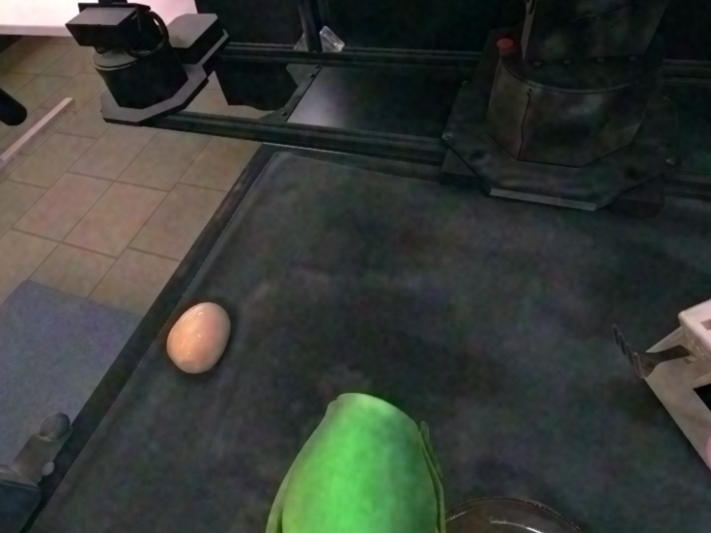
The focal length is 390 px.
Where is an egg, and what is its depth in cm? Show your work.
Pixel: (200, 329)
Endpoints: (179, 367), (220, 306)
Size in pixels = √((220 - 179)² + (367 - 306)²) = 73 px
Real size ≈ 5.6 cm
Distance = focal length × real size / size in pixels = 390 × 5.6 / 73 = 29.9 cm
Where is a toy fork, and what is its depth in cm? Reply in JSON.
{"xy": [648, 361], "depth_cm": 21.9}
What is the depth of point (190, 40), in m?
0.572
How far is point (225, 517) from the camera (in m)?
0.269
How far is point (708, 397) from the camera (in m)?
0.258
